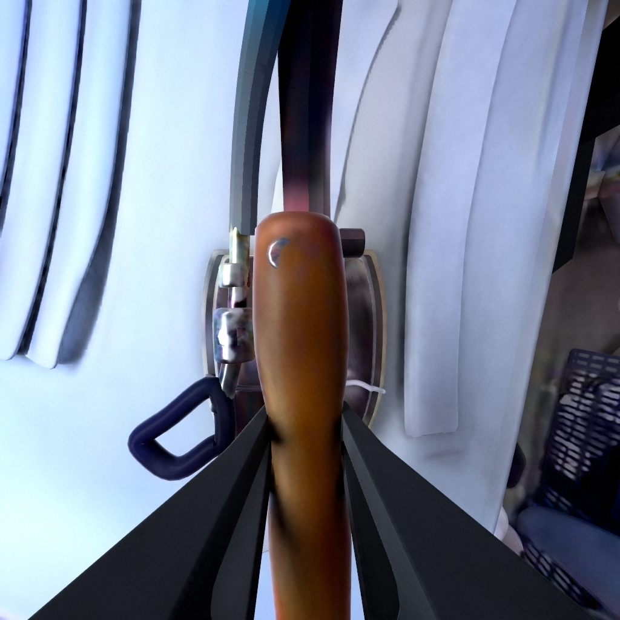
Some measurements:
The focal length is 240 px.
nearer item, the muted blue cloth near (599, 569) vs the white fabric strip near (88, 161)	white fabric strip
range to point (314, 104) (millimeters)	103
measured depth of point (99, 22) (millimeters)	173
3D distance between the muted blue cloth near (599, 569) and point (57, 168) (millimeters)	1585
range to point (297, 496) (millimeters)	80
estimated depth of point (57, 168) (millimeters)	176
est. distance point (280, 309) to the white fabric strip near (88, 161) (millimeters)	218
